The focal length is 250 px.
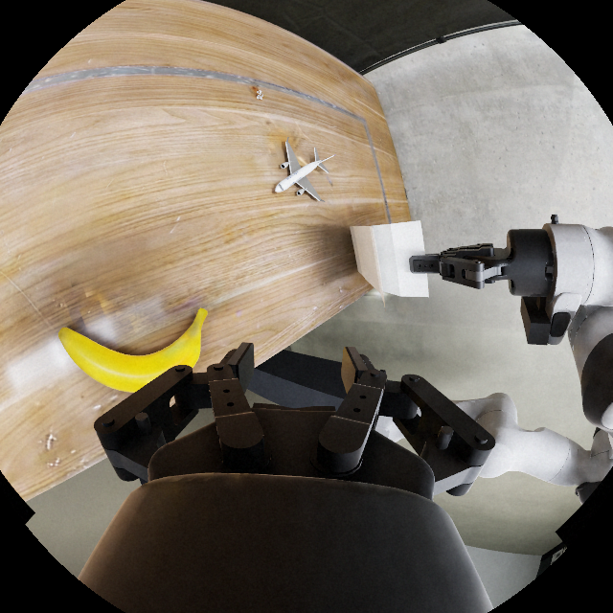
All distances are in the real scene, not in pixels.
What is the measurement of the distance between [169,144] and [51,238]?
0.18 metres

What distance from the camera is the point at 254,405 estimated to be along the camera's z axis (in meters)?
0.09

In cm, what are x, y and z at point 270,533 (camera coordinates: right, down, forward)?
(-0.4, 2.4, 1.8)

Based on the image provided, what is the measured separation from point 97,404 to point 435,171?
102.9cm

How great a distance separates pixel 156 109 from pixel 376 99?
2.752ft

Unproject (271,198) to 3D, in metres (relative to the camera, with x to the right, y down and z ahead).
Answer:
(-0.054, -0.167, 0.353)

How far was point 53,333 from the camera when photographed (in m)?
0.15

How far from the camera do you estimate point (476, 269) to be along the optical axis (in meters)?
0.19

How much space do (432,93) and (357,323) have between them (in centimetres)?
105.6

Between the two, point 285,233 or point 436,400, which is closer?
point 436,400

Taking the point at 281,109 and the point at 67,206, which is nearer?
the point at 67,206

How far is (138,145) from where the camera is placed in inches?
7.78

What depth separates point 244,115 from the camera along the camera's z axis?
30.0 centimetres

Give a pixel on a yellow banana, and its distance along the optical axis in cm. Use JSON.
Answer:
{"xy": [109, 367], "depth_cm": 17.5}

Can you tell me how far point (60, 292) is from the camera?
0.16m

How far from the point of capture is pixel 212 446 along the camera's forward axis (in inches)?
2.36

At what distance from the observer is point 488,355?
78.5cm

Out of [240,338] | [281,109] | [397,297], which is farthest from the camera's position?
[397,297]
